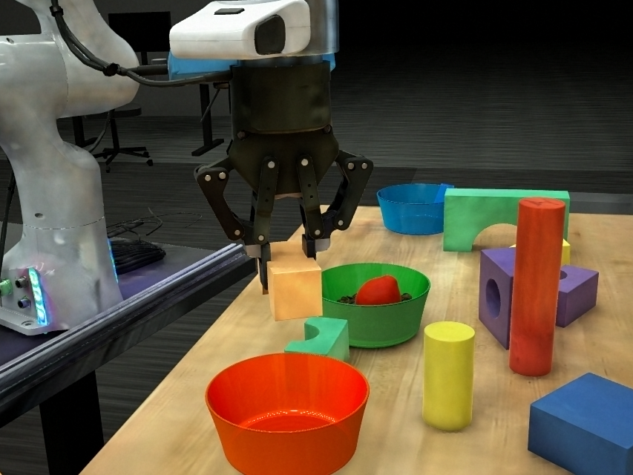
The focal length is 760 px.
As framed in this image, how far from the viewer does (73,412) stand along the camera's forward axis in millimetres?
1153

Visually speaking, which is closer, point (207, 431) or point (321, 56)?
point (321, 56)

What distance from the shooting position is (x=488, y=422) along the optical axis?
598mm

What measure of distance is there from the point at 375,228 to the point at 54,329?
471 millimetres

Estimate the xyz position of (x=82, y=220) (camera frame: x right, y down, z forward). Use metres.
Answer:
(-0.315, -0.023, 1.013)

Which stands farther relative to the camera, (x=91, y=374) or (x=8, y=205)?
(x=91, y=374)

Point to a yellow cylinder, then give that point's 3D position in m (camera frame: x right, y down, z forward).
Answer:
(441,414), at (0.095, 0.135, 0.585)

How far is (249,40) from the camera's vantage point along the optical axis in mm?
473

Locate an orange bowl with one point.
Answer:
(270, 429)

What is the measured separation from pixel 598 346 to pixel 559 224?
0.163 meters

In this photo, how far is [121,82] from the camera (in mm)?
1012

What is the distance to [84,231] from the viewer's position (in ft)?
3.341

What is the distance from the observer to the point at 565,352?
2.336 feet

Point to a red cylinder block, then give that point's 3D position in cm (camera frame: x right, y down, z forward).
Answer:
[527, 287], at (17.7, 4.2, 64.4)

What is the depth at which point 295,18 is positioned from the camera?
50.5 cm

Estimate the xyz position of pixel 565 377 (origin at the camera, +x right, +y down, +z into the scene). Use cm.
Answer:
(21.5, 12.1, 66.6)

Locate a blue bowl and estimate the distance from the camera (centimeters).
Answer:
[413,208], 104.4 centimeters

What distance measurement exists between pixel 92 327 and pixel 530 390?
0.585 meters

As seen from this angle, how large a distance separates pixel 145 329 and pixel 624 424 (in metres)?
0.718

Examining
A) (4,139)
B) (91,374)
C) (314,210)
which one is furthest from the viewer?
(91,374)

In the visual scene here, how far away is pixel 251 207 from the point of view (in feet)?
1.948
